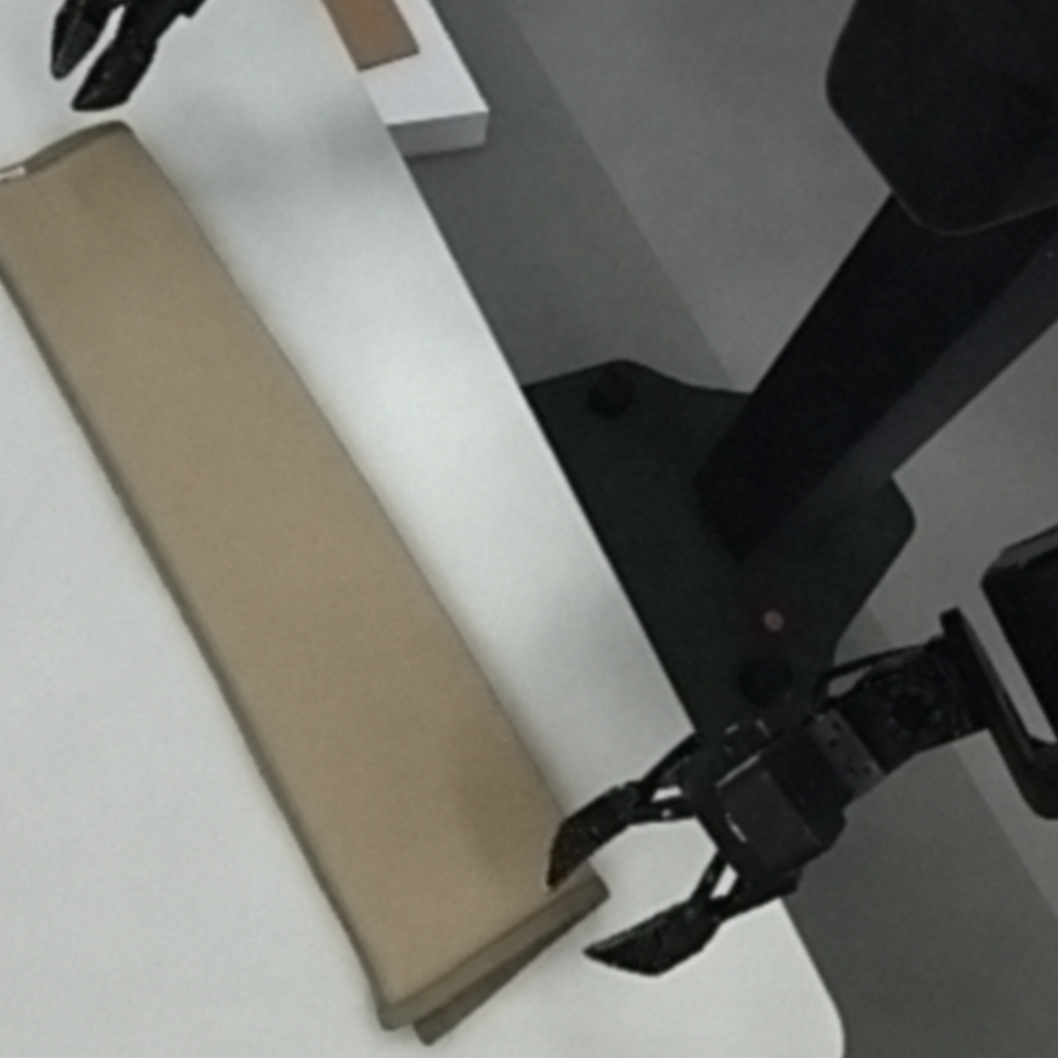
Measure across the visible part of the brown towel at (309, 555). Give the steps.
Actual size ≈ 17.1 cm
Endpoints: (184, 621), (388, 515)
Size in pixels = √((388 - 184)² + (621 - 515)²) = 230 px
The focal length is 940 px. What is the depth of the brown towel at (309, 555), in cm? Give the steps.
Distance from the camera = focal length · actual size / size in pixels = 940 · 17.1 / 230 = 69.9 cm
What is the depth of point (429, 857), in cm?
64.2
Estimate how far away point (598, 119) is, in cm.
214.0
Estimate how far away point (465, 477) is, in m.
0.795
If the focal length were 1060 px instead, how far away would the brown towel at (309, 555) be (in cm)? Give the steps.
Distance from the camera = focal length · actual size / size in pixels = 1060 · 17.1 / 230 = 78.8 cm
